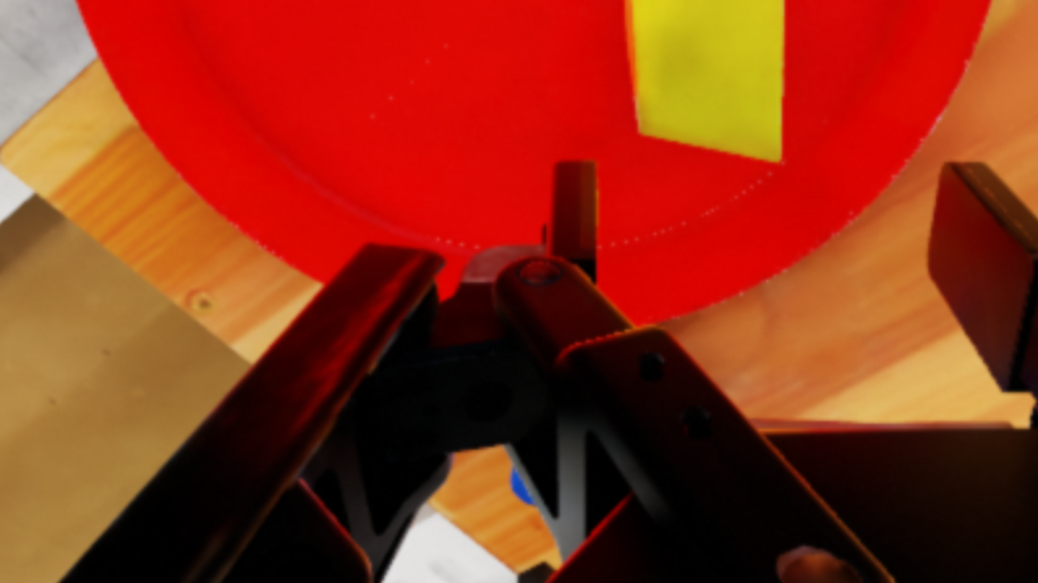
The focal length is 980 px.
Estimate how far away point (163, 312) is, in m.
0.38
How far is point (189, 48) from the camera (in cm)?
21.8
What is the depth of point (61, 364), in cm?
39.1
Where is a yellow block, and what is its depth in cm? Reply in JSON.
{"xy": [691, 24], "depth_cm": 17.5}
